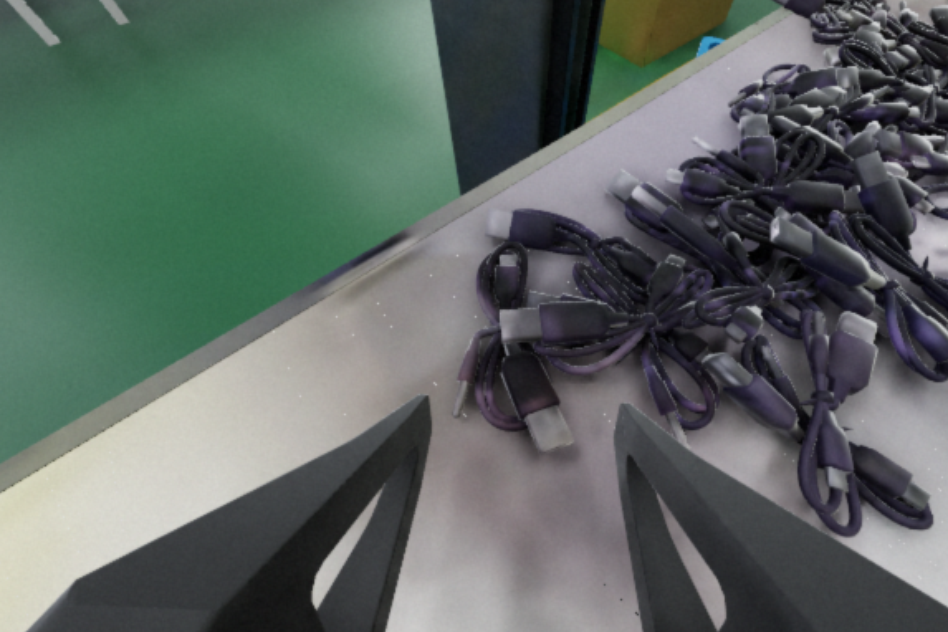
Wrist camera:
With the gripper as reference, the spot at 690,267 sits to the right.
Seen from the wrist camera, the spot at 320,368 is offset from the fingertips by 0.08 m to the left.
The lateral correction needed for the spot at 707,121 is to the right.
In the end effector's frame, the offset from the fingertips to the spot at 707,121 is 0.10 m to the right, 0.07 m up and 0.17 m forward.
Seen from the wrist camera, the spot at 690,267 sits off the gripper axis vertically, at 0.02 m up.
